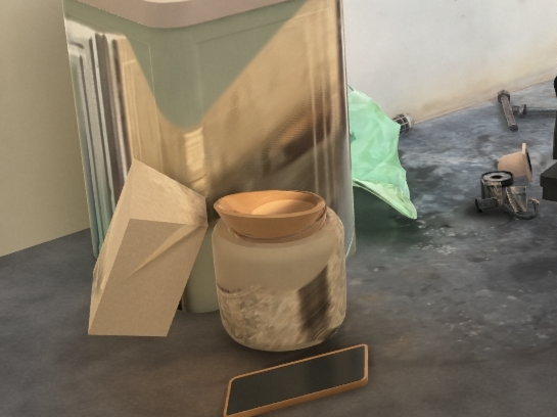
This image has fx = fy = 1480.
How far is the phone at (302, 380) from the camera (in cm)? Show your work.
True span ~ 15.3 cm
Opposite edges: (225, 401), (367, 364)
Span in the image = sqrt((367 - 225)**2 + (401 - 364)**2) = 147 px
Distance from the camera = focal length * true span / span in the image = 1480 * 15.3 / 147 = 154.0 cm
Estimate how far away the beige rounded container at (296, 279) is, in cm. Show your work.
True span ~ 13.9 cm
Opposite edges: (216, 288), (346, 274)
Span in the image = sqrt((346 - 216)**2 + (288 - 274)**2) = 131 px
Distance from the camera = focal length * true span / span in the image = 1480 * 13.9 / 131 = 157.0 cm
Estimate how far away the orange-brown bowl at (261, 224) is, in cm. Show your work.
True span ~ 10.4 cm
Opposite edges: (218, 214), (318, 214)
Span in the image = 318 - 218 = 100 px
Distance from the camera = focal length * true span / span in the image = 1480 * 10.4 / 100 = 153.9 cm
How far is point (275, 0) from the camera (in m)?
1.603
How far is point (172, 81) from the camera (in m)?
1.566
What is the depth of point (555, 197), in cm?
167.3
